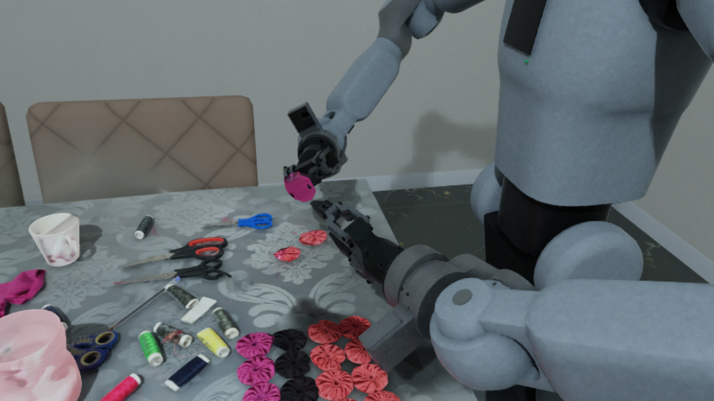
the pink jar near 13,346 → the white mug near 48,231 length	32 cm
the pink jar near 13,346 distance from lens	65 cm
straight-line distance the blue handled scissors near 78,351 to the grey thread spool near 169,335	12 cm
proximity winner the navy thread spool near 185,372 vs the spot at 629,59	The spot at 629,59
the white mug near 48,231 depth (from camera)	92 cm
